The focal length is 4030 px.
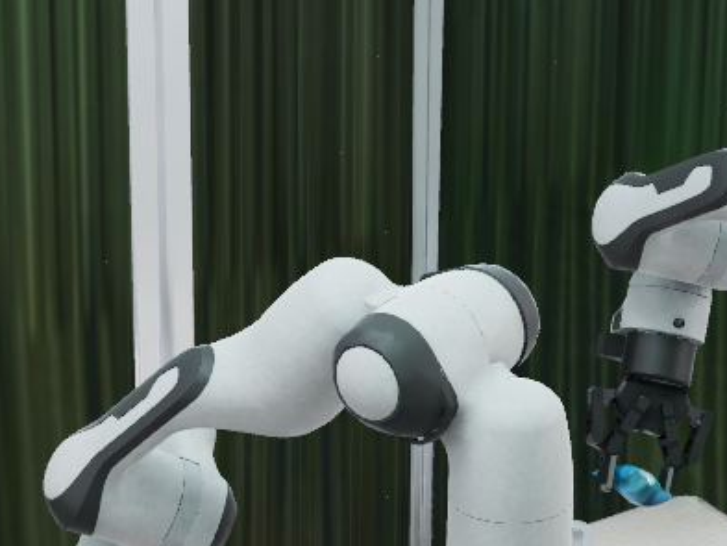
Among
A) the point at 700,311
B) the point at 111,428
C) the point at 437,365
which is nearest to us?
the point at 437,365

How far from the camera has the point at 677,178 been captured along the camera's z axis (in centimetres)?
402.2

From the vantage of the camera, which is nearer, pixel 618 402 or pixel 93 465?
pixel 93 465

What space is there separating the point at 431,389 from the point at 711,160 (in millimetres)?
641

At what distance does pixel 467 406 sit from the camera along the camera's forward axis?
11.403 feet

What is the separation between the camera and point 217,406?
362.9 centimetres

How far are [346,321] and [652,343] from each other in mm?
728

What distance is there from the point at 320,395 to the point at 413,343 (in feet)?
0.564

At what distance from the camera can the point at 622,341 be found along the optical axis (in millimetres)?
4278

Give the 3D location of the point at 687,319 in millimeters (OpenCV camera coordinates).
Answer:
(337, 48, 4197)

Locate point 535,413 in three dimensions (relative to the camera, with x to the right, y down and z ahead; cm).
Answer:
(14.8, 12.1, 347.1)

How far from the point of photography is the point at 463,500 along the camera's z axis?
350.1 cm

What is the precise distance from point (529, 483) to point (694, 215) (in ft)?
1.985

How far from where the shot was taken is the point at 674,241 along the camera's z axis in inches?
161.38

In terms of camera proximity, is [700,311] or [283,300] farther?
[700,311]

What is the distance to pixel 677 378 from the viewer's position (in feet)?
13.775

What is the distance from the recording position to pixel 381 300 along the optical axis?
139.61 inches
